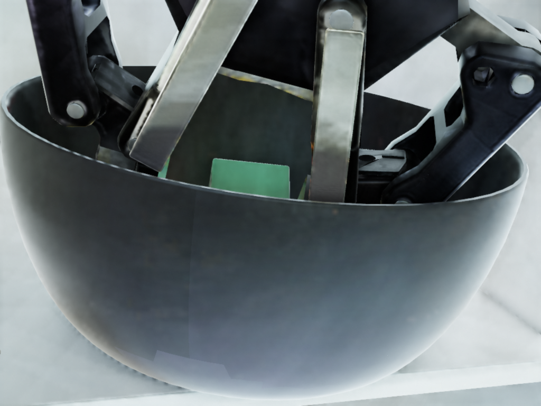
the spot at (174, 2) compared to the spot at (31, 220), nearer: The spot at (174, 2)
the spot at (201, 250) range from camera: 8.4 inches
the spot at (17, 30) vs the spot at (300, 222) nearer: The spot at (300, 222)
